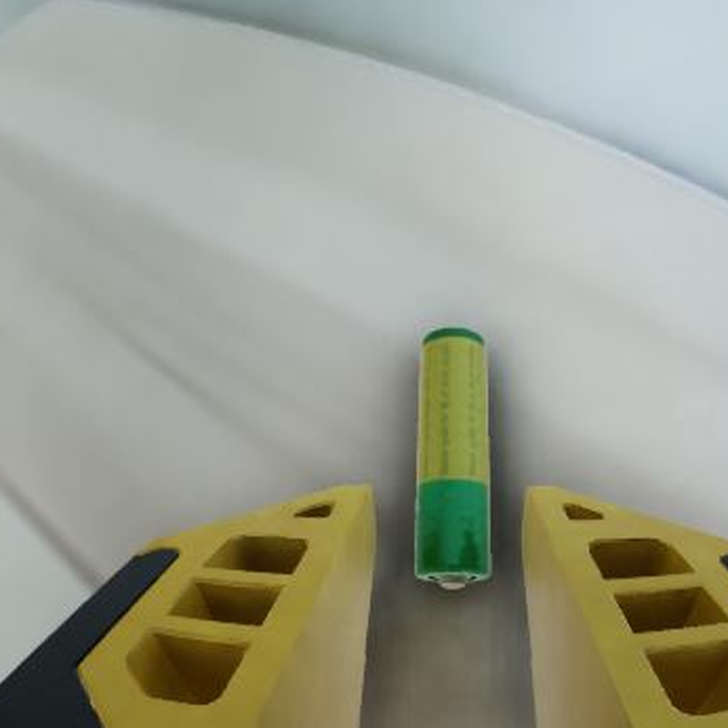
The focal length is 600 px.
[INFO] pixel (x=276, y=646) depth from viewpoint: 52 millimetres
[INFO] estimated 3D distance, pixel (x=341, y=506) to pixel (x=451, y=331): 47 millimetres
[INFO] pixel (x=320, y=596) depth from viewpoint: 63 millimetres
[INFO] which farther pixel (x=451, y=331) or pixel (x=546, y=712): pixel (x=451, y=331)
